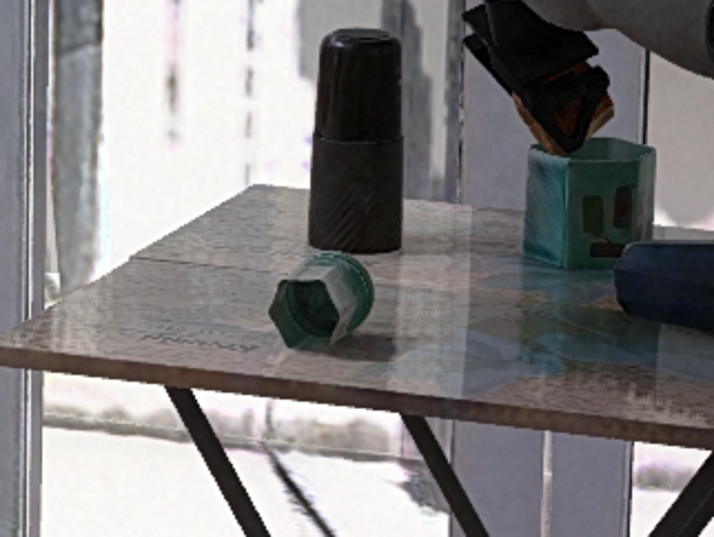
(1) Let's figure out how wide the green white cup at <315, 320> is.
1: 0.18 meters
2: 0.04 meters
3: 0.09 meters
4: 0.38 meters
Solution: 3: 0.09 meters
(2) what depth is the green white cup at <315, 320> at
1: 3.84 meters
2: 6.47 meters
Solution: 1: 3.84 meters
